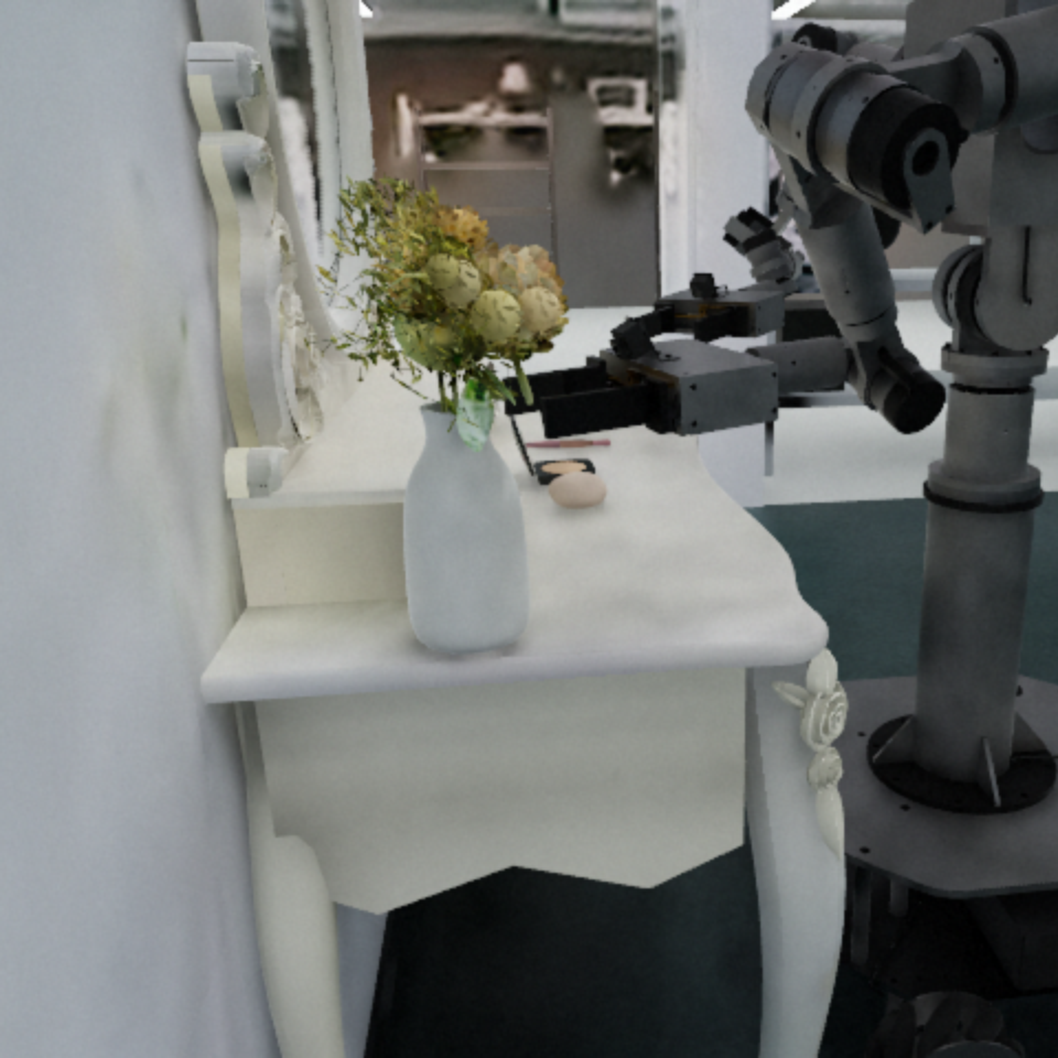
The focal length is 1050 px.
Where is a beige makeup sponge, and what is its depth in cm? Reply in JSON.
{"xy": [583, 497], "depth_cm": 108.5}
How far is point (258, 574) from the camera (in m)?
0.85
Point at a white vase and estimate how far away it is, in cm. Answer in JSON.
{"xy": [446, 530], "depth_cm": 72.5}
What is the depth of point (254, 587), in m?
0.85
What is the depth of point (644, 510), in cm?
109.5
